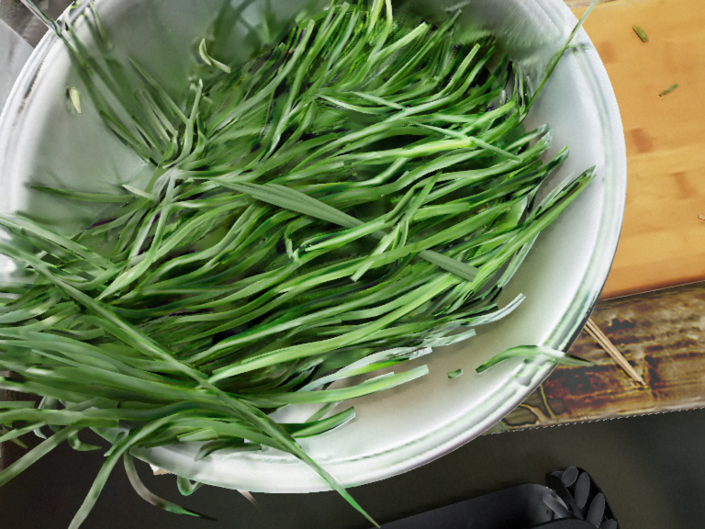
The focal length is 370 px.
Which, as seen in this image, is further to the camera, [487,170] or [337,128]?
[337,128]

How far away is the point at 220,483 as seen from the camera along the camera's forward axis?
18.0 centimetres

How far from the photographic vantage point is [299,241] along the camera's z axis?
0.259 meters

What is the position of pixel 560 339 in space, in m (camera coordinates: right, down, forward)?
(0.104, 0.037, 0.185)

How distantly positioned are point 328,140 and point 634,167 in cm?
25.0

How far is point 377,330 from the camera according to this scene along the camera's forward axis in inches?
8.84

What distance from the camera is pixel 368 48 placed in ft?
0.979

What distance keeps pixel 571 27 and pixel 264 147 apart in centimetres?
21.9

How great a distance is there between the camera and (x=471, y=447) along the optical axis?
0.927 meters

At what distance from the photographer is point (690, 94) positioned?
1.027ft

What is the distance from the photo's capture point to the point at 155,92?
0.312 metres

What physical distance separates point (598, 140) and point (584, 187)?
0.096ft

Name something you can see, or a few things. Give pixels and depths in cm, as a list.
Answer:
- green chive leaf (392,234): 23.5 cm

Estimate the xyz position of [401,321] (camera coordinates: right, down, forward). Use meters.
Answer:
(0.032, 0.037, 0.241)

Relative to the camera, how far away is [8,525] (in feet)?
3.135

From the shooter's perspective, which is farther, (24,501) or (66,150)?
(24,501)

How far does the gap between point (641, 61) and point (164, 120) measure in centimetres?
41.3

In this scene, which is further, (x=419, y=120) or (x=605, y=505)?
(x=605, y=505)
